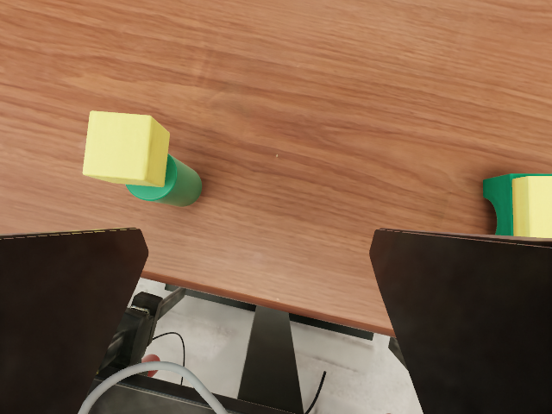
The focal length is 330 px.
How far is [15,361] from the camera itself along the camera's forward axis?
0.186ft

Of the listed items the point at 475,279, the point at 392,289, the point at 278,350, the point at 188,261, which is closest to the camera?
the point at 475,279

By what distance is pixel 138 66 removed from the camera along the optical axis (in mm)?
245

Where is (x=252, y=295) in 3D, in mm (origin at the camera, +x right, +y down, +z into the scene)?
(-17, 63, 237)

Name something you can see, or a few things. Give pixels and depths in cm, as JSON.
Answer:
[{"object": "green cylinder", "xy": [176, 185], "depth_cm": 18.2}, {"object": "yellow cube", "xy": [115, 156], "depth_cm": 15.1}]

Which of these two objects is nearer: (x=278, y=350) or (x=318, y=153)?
(x=318, y=153)

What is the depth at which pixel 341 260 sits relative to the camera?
23.7 centimetres

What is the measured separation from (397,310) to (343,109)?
0.184 meters

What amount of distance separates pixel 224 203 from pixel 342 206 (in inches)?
3.36

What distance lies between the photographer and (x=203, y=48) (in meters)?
0.246

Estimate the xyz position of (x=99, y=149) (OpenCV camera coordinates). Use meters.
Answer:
(-0.080, -0.026, 0.151)

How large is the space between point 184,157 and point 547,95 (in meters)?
0.268

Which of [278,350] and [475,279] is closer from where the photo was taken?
[475,279]

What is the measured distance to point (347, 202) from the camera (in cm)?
23.9

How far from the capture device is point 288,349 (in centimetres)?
55.7

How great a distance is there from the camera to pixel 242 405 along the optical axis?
0.217 metres

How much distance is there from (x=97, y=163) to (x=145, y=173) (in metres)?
0.022

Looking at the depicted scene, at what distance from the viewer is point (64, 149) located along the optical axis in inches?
9.56
